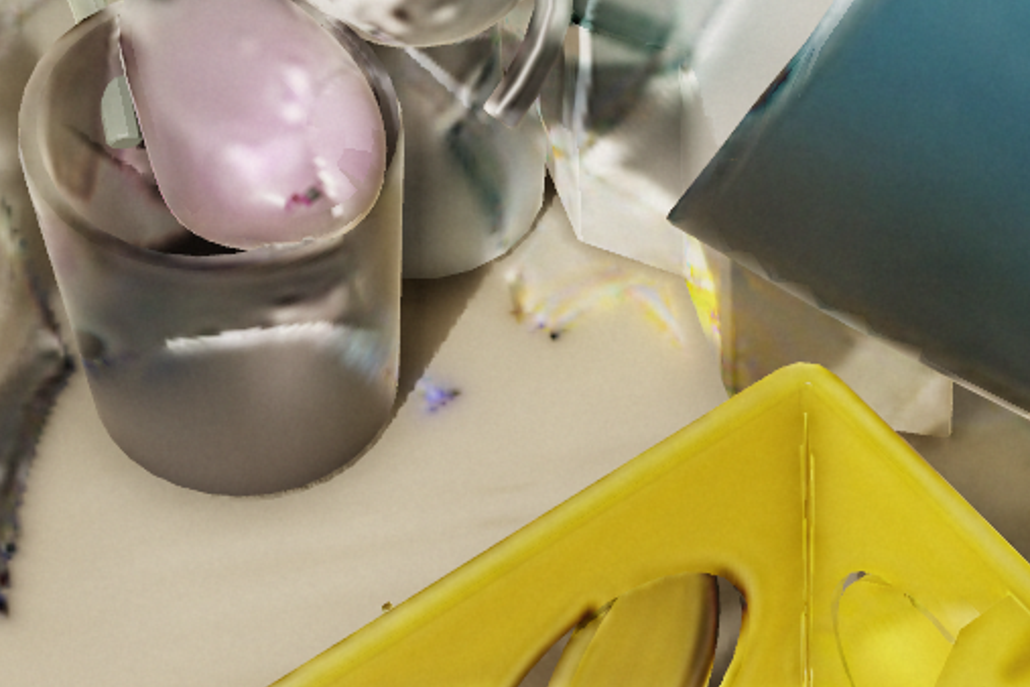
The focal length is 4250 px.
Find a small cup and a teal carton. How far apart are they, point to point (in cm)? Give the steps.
Small cup: pixel (187, 275), depth ≈ 33.6 cm
Teal carton: pixel (1016, 127), depth ≈ 31.8 cm
Offset in the image plane ≈ 6.5 cm
Depth offset = 33.6 - 31.8 = 1.8 cm
Distance = √(offset in the image plane² + depth offset²) = √(6.5² + 1.8²) = 6.7 cm
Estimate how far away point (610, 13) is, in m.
0.358
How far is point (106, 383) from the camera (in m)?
0.352
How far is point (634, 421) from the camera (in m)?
0.362
